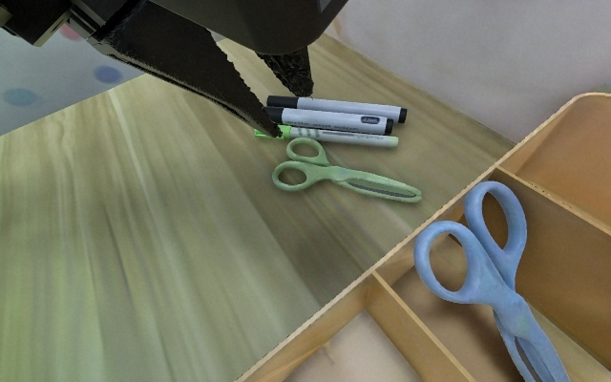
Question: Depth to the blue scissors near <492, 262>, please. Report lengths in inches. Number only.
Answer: 4.5

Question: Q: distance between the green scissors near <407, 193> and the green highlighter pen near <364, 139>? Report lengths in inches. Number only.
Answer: 2.6

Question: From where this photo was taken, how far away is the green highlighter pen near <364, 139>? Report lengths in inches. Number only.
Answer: 9.3

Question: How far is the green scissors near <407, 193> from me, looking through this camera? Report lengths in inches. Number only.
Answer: 8.0

